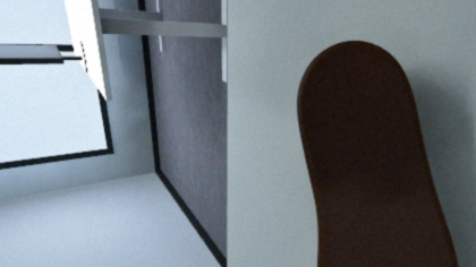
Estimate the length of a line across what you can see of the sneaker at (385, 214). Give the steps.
Physical span ≈ 7.3 cm
Opposite edges: (317, 223), (441, 207)
Span in pixels = √((441 − 317)² + (223 − 207)²) = 125 px
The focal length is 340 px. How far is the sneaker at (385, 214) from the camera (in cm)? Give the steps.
Distance from the camera = focal length × physical span ÷ span in pixels = 340 × 7.3 ÷ 125 = 19.9 cm
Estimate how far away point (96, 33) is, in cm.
158.4
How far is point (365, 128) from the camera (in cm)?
19.5
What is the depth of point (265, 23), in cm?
35.2
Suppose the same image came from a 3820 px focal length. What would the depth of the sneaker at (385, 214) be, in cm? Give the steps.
Distance from the camera = focal length × physical span ÷ span in pixels = 3820 × 7.3 ÷ 125 = 223.1 cm
